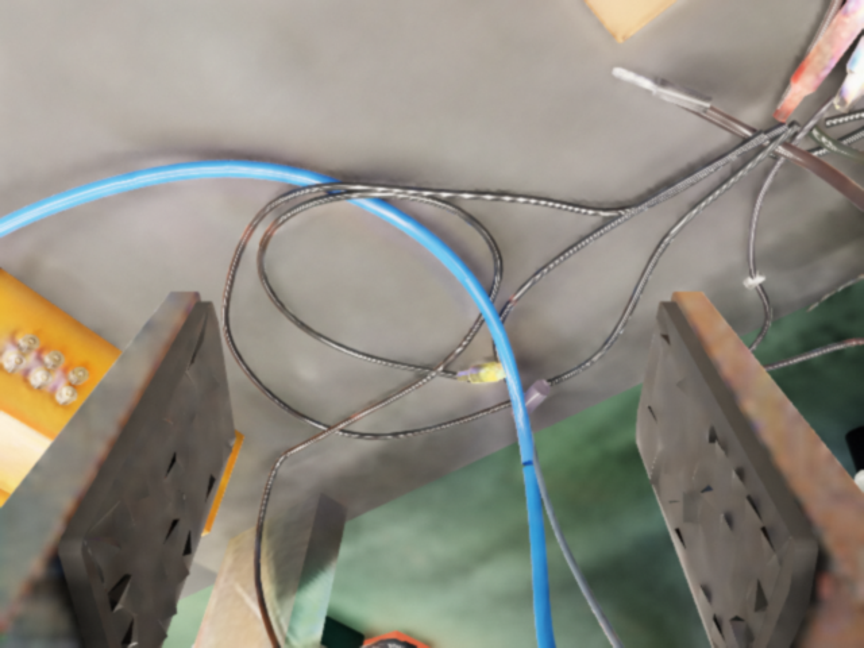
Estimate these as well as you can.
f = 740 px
how far is the hand from the blue cable located at (286, 170) at the finger tips
Options: 4.5 inches | 8.6 inches | 31.8 inches | 16.5 inches
Answer: 8.6 inches
Distance and direction, both horizontal and vertical, from the gripper's aim to the surface at (666, 550)?
Options: 6.1 inches left, 12.5 inches down | 6.1 inches right, 12.5 inches down | 6.1 inches left, 12.5 inches up | 6.1 inches right, 12.5 inches up
Answer: 6.1 inches right, 12.5 inches down
wrist view, fingers at the long blue cable located at (537, 564), up or down?
Options: up | down
Answer: down
Need to align with the reddish connector located at (807, 83): what's my horizontal and vertical correction?
Options: 4.9 inches right, 0.1 inches up | 4.9 inches left, 0.1 inches up
Answer: 4.9 inches right, 0.1 inches up
